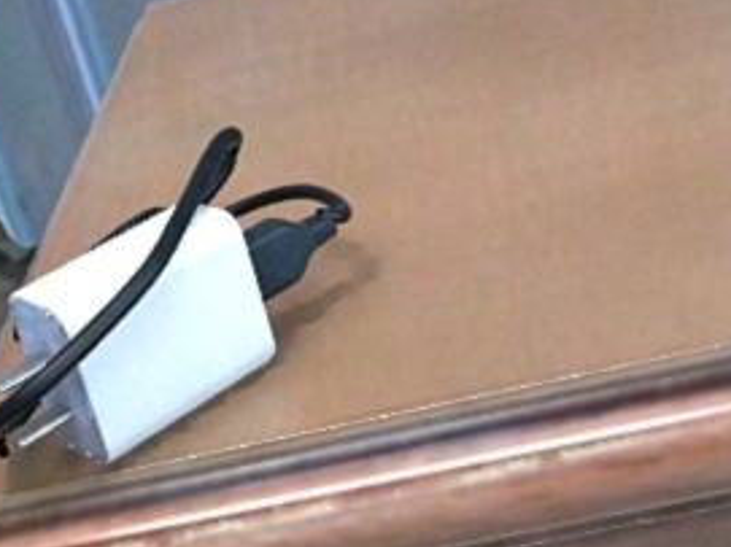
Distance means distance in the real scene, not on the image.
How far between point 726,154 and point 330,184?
4.27 inches

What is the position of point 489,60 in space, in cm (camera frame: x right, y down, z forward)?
(3.9, -6.7, 51.6)

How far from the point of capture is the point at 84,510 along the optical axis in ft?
1.107

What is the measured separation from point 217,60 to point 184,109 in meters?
0.048

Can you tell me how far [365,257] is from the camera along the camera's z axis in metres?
0.404

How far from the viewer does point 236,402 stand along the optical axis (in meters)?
0.353

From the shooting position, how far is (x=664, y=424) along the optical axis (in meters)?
0.321

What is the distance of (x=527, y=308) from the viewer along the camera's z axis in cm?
36.0

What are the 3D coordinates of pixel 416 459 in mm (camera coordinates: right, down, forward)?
(10, 36, 328)

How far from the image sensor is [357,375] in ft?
1.151

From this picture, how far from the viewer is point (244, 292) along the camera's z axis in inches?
13.91

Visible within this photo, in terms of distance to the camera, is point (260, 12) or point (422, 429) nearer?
point (422, 429)

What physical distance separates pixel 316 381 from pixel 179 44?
29.7cm

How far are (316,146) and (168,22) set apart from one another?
0.639 feet

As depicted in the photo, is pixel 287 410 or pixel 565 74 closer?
pixel 287 410

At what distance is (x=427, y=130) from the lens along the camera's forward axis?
473 mm

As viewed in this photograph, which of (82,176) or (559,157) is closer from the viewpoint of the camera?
(559,157)
